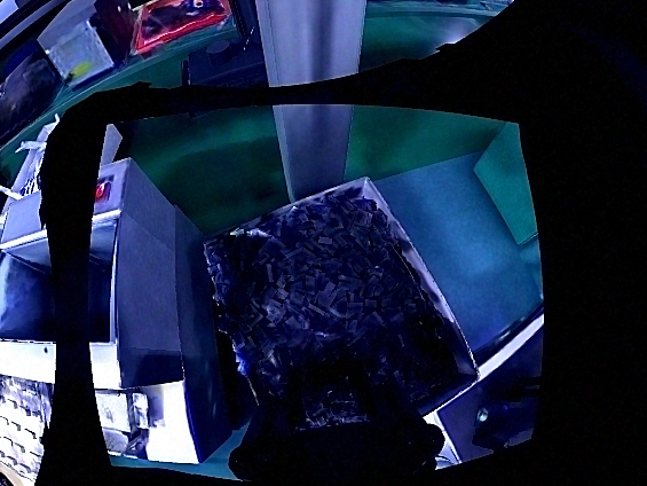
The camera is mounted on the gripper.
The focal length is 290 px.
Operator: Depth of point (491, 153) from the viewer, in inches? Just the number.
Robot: 10.5
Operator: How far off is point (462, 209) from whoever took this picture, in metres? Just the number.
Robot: 0.292
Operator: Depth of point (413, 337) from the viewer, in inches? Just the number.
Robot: 7.9
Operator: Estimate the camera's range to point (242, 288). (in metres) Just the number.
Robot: 0.192
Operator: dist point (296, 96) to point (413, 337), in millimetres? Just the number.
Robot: 210
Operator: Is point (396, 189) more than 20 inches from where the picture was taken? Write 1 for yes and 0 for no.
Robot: 0
